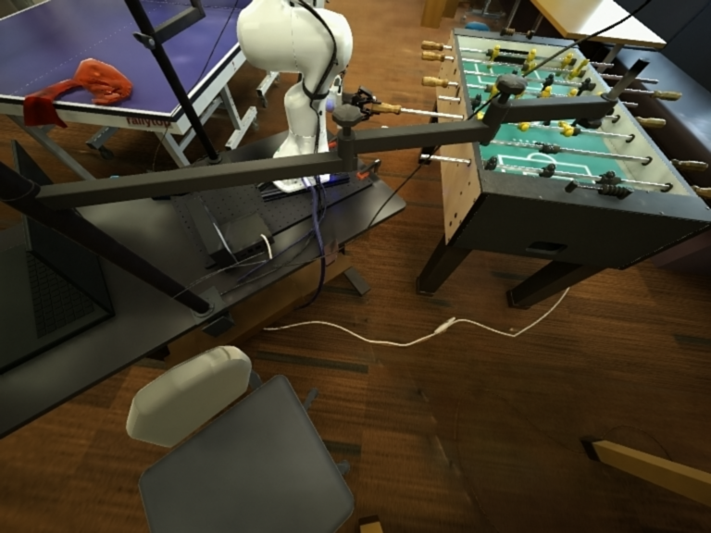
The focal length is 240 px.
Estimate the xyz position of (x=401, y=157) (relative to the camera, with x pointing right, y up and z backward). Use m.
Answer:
(0.420, 0.998, -2.164)

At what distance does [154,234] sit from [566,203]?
126.9 centimetres

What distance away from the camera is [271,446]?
70.0 centimetres

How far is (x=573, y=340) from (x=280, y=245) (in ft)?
5.695

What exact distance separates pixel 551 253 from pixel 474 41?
1.362 metres

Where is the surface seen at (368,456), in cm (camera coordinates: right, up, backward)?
(6.2, -87.6, -108.6)

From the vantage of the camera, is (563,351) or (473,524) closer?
(473,524)

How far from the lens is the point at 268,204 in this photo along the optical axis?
0.773m

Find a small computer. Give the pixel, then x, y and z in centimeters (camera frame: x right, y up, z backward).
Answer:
[241,237], at (-32.1, 8.2, -66.2)

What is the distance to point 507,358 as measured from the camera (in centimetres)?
132.9

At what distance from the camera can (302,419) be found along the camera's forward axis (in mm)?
739

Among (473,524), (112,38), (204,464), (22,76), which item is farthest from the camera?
(112,38)

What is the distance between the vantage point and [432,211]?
1854mm

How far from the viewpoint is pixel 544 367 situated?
1.313m

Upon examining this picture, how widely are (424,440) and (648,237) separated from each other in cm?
118.9

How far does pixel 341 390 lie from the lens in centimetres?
121.4

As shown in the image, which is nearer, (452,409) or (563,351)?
(452,409)

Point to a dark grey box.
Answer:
[205, 224]

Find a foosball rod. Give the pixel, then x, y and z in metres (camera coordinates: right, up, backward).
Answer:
(528, 57), at (0.999, 1.207, -1.364)

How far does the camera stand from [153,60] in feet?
4.178
